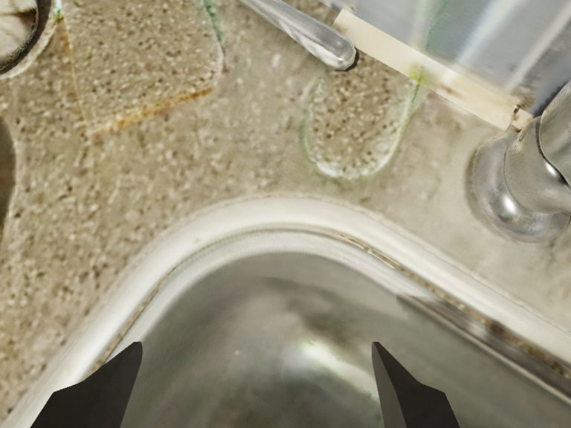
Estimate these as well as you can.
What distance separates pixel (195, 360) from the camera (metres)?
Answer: 0.323
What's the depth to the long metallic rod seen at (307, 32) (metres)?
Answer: 0.252
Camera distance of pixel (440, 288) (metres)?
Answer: 0.225
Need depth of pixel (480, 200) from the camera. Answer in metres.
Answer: 0.234
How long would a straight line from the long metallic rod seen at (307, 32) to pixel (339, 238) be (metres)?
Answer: 0.110
